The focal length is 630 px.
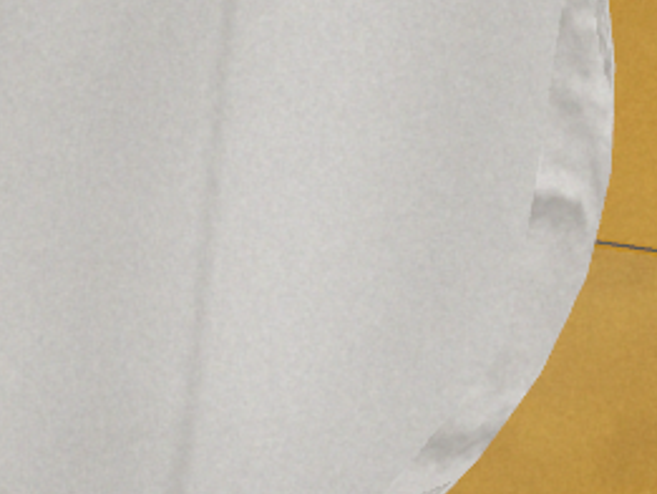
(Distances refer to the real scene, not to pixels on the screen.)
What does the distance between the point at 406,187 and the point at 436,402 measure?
2.15 inches

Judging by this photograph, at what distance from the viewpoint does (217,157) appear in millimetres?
161

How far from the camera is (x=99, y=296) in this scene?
0.160 m

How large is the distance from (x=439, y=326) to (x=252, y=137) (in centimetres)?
6.7

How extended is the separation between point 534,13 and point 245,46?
0.251 ft

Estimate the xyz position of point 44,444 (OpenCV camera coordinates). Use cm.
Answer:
(-7.5, 5.1, 15.0)

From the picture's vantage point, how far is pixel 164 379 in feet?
0.522

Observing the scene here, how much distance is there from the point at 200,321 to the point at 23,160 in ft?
0.217

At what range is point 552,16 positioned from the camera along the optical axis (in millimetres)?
149

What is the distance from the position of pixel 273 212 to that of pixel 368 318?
3.6 centimetres

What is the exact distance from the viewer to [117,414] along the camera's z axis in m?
0.156

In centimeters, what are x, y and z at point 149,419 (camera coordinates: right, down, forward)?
(-4.7, 4.4, 15.6)

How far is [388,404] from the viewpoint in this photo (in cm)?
15.2

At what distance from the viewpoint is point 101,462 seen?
0.149 meters

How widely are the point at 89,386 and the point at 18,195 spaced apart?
0.055 meters

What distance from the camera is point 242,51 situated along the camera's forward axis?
162 mm

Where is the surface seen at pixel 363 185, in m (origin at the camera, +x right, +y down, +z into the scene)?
(0.009, -0.016, 0.162)

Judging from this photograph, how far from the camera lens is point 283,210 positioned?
0.161m
